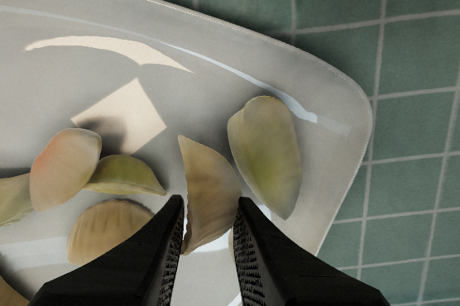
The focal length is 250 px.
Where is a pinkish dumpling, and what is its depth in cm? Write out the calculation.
Location: (69, 160)
Edges: (41, 152), (84, 186)
Span in the image = √((84 − 41)² + (186 − 152)²) = 55 px
True span ≈ 2.6 cm
Distance from the camera = focal length × true span ÷ span in the image = 250 × 2.6 ÷ 55 = 11.8 cm
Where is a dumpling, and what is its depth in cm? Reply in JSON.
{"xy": [203, 219], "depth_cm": 9.7}
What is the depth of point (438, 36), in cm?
13.2
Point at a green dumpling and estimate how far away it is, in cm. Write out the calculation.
Location: (263, 161)
Edges: (237, 166), (300, 152)
Span in the image = √((300 − 237)² + (166 − 152)²) = 65 px
True span ≈ 3.3 cm
Distance from the camera = focal length × true span ÷ span in the image = 250 × 3.3 ÷ 65 = 12.7 cm
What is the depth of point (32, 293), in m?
0.165
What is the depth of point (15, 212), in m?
0.128
